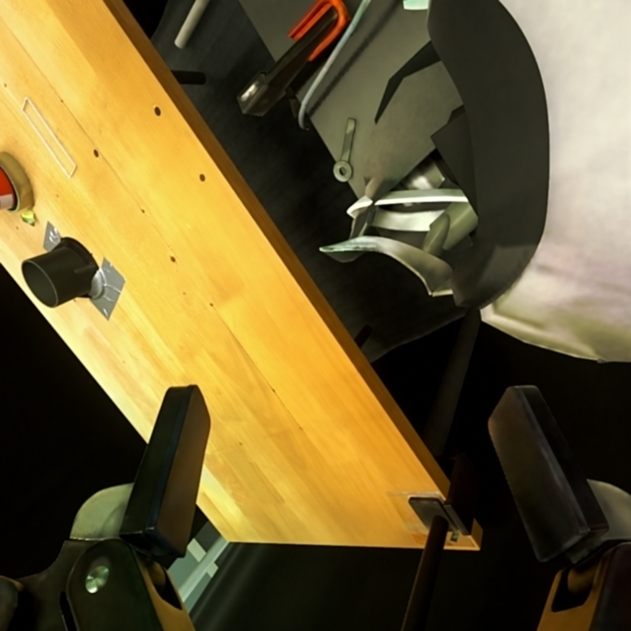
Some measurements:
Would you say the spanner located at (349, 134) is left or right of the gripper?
Right
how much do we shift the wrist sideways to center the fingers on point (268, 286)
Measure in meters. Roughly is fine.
Left 0.07 meters
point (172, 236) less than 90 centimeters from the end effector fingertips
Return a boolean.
True
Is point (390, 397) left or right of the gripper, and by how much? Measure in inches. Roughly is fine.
Right 3 inches
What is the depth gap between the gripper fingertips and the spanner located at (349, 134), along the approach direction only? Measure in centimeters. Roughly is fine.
28 centimeters
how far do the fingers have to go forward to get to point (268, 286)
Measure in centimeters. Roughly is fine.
26 centimeters
